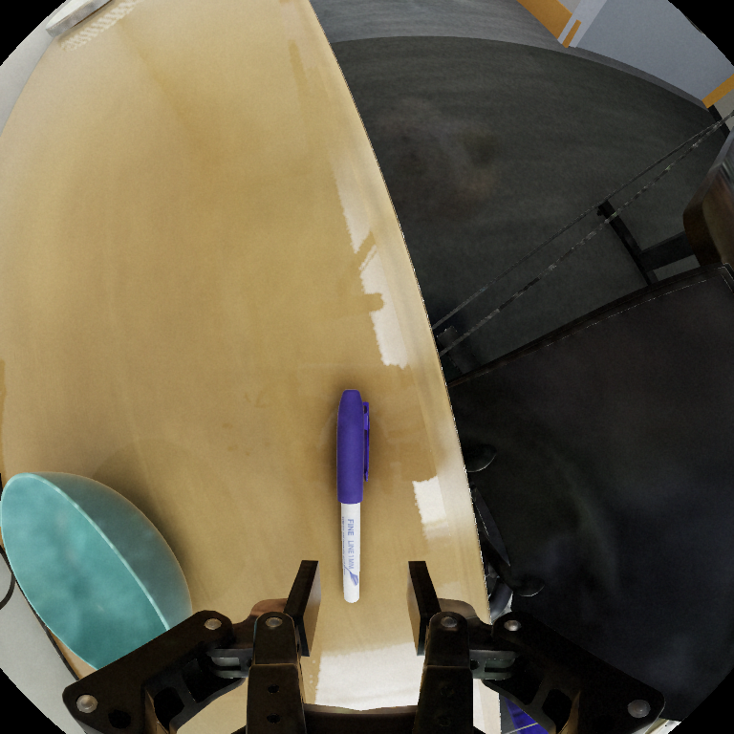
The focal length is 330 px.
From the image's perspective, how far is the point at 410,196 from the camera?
39.83 inches

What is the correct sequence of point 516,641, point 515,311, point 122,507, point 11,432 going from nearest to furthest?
point 516,641
point 122,507
point 11,432
point 515,311

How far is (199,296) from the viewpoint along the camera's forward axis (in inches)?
7.31

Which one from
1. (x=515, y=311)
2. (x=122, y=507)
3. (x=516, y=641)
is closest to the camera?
(x=516, y=641)

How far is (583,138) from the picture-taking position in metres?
1.049

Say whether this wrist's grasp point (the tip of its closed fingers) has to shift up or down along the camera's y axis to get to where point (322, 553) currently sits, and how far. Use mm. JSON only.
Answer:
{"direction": "down", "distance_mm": 29}

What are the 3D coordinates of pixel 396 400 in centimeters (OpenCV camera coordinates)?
(1.7, 2.0, 18.7)

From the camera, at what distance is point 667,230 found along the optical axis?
1049 millimetres

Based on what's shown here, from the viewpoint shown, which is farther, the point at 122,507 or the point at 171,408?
the point at 171,408

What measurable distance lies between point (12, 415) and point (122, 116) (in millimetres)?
309

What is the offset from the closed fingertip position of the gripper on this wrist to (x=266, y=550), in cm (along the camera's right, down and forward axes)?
(-6.3, 2.9, 6.4)

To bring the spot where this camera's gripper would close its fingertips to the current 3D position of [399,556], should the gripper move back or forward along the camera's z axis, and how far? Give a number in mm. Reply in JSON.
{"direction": "forward", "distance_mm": 66}

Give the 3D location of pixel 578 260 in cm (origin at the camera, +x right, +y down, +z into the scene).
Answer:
(80.9, -40.7, 102.3)

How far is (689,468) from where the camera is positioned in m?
0.113

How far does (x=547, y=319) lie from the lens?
1.011m

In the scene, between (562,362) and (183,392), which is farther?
(183,392)

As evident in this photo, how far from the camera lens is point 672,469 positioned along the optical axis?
124 mm

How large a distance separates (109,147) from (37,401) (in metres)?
0.239

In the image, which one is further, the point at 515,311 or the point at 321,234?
the point at 515,311

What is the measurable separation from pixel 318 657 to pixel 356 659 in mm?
29

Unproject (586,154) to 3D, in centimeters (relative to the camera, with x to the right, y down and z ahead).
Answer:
(101.5, -98.4, 104.5)

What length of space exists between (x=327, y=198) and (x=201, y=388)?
0.472 ft

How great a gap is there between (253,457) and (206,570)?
0.325 ft

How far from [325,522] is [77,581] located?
0.240 meters

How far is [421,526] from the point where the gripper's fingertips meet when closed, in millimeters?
76

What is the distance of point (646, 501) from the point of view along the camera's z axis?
0.150 m

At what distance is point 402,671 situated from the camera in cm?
18.1
